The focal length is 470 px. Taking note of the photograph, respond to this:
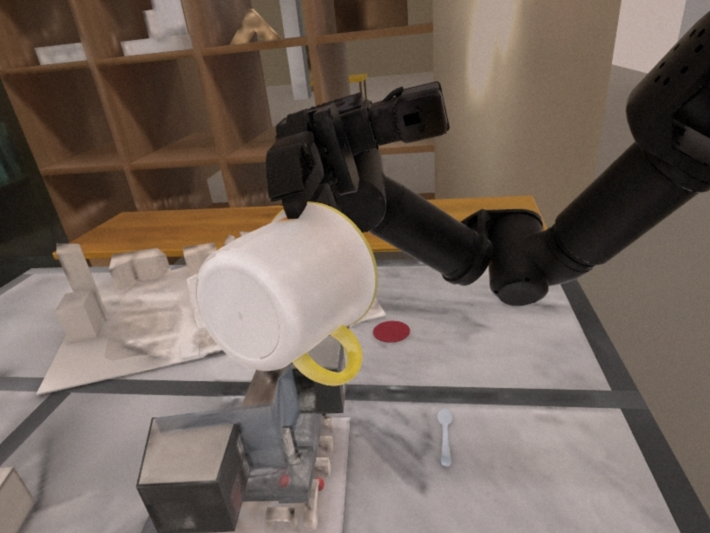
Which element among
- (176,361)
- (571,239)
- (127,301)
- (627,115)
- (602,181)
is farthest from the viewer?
(127,301)

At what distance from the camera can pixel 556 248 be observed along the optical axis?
605 mm

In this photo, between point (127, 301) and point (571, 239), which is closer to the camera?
point (571, 239)

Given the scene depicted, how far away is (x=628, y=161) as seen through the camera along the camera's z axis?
512 millimetres

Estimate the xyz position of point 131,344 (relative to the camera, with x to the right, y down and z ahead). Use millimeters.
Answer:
(-558, 195, 1168)

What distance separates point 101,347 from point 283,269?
109.5cm

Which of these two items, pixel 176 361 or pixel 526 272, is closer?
pixel 526 272

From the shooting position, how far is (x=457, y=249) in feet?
2.046

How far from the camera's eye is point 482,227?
0.661 metres

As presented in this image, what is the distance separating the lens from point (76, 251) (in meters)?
1.216

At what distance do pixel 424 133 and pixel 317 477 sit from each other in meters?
0.576

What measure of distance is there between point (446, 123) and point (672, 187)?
24.1cm

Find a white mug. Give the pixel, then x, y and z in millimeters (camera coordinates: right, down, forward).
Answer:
(317,253), at (-24, -8, 302)

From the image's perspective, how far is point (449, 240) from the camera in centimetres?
61.7

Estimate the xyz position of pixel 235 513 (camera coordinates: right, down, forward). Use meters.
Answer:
(-0.157, 0.325, 0.606)

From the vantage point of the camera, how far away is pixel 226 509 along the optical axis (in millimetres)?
577

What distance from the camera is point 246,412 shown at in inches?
24.98

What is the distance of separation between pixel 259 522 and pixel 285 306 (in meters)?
0.572

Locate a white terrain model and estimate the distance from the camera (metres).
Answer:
(120, 340), 1.186 metres
